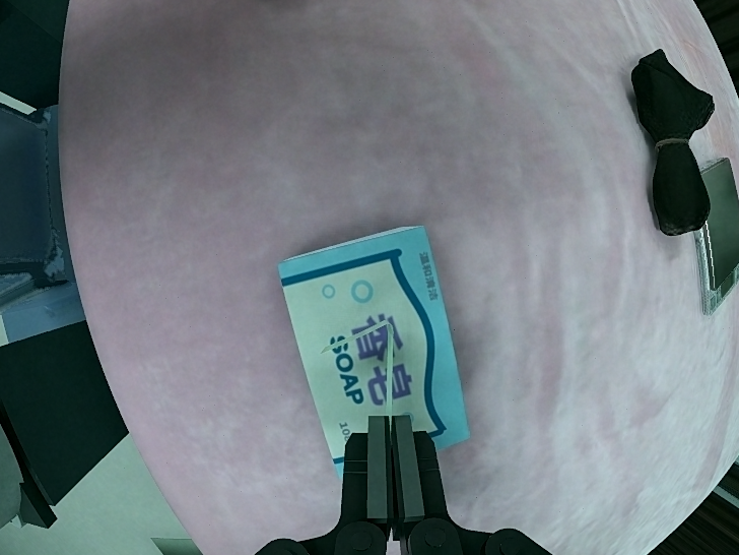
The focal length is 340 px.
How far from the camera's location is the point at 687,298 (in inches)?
7.61

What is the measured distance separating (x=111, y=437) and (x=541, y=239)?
0.432 m

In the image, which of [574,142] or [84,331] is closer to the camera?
[574,142]

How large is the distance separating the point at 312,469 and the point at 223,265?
0.389 ft

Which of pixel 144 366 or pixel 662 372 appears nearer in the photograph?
pixel 144 366

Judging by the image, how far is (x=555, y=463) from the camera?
0.607 ft

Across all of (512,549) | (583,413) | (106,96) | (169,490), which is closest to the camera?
(512,549)

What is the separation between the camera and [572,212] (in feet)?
0.565

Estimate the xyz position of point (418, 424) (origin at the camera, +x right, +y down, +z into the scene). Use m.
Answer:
(0.021, 0.062, 0.133)

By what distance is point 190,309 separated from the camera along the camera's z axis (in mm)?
152

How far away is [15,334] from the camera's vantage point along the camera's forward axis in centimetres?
42.1

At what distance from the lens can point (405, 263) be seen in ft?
0.418

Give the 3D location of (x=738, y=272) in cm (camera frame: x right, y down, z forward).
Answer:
(37.5, -0.3, 19.5)

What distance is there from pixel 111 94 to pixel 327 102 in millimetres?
132

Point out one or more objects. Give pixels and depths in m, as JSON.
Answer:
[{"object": "digital scale", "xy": [724, 243], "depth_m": 0.180}]

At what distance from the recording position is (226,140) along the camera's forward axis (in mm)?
148

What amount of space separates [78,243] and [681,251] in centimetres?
41.7

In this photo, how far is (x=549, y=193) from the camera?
0.556 feet
